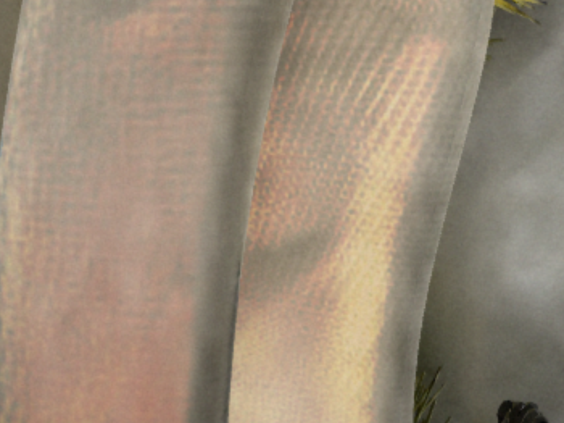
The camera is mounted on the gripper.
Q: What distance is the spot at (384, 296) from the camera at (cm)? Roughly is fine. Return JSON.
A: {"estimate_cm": 10}
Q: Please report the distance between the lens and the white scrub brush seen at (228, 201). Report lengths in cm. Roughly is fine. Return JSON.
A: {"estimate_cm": 7}
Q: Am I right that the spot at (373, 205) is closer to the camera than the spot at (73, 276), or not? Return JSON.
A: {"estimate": false}
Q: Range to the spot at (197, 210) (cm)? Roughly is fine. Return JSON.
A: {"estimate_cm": 6}
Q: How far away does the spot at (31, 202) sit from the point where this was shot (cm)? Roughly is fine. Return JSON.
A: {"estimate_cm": 7}
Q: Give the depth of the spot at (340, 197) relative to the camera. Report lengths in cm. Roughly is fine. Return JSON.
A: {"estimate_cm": 10}
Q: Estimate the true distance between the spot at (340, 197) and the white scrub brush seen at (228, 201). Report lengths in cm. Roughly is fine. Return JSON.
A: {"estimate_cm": 3}
